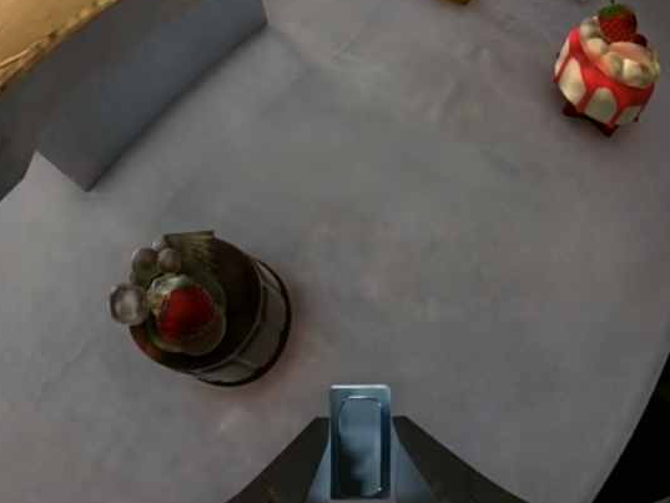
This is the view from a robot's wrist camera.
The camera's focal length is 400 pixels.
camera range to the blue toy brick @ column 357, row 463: 90 millimetres
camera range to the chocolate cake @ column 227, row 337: 128 millimetres
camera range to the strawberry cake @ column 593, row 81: 177 millimetres
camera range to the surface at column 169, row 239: 125 millimetres
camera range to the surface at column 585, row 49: 173 millimetres
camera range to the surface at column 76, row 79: 64 millimetres
